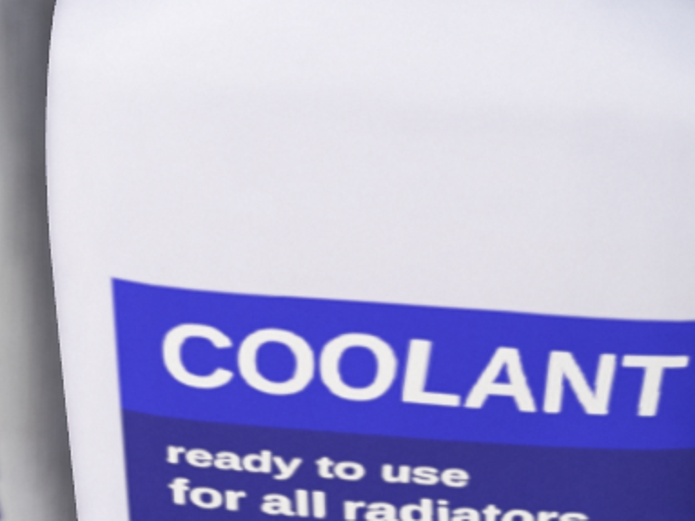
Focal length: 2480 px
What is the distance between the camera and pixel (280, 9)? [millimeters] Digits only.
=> 357
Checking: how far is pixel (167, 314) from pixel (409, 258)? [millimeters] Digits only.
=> 42
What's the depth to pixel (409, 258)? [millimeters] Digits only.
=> 382
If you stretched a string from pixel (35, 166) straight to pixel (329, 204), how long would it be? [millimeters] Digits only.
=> 54
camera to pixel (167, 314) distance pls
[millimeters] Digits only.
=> 396
